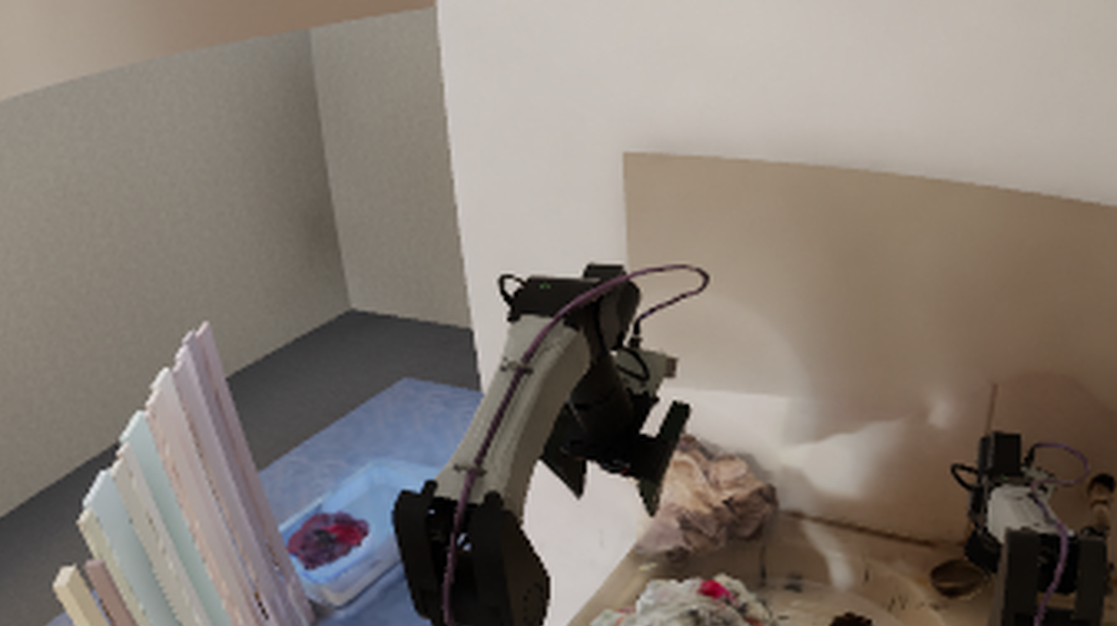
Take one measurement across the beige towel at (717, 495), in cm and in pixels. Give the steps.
Actual span ≈ 18.0 cm
Endpoints: (684, 559), (737, 457)
Span in pixels = √((737 − 684)² + (559 − 457)²) = 115 px
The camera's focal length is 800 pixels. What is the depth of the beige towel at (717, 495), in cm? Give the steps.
Depth = focal length × actual span ÷ span in pixels = 800 × 18.0 ÷ 115 = 125.2 cm
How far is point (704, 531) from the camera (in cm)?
120.2
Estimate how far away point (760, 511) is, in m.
1.209
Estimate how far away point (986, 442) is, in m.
0.925
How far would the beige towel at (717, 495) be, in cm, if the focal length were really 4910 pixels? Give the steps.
Depth = focal length × actual span ÷ span in pixels = 4910 × 18.0 ÷ 115 = 768.5 cm
